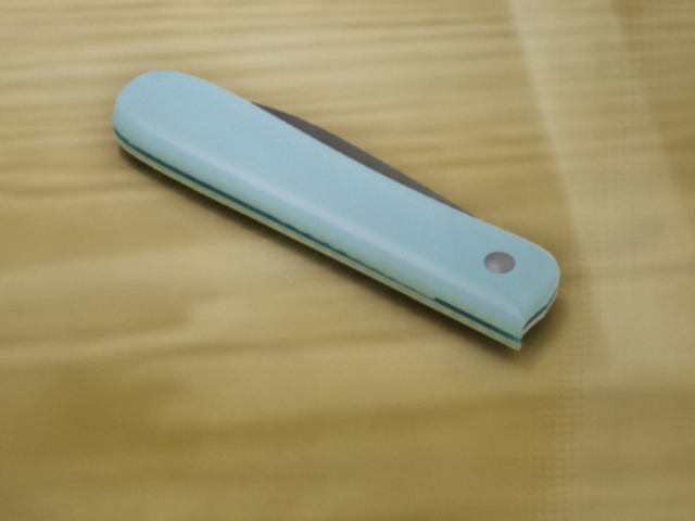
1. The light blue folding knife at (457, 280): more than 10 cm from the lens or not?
Yes.
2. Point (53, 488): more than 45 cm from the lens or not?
No.
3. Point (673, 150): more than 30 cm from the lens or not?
Yes.
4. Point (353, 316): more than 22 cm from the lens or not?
Yes.
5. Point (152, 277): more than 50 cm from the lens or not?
No.
